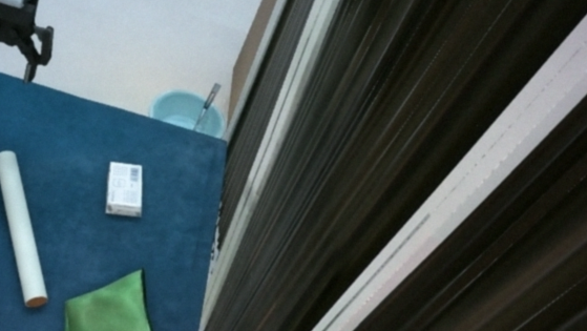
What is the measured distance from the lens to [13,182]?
1.330m

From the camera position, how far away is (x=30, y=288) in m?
1.228

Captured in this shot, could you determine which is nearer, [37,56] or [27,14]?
[27,14]

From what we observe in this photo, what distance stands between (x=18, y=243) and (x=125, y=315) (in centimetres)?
21.7

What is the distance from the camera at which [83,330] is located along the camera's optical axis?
4.019 feet

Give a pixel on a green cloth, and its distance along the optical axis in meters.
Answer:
(121, 321), 1.255 meters

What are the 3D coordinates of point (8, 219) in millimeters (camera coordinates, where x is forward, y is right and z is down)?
(1299, -486, 91)

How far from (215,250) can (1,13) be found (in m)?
1.174

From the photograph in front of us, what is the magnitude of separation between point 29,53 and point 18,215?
0.280 m

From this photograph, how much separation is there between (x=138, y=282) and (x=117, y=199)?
0.188 m

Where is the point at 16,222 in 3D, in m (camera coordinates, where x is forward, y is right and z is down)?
(1.288, -0.470, 0.096)

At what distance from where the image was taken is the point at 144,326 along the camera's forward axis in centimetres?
125.6

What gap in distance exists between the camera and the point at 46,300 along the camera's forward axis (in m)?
1.241

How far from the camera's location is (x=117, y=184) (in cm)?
140.6

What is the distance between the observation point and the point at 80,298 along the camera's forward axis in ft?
4.147

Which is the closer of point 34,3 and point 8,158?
point 34,3

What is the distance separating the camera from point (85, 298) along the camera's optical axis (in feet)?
4.150

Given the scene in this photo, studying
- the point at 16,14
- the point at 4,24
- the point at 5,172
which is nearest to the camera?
the point at 16,14
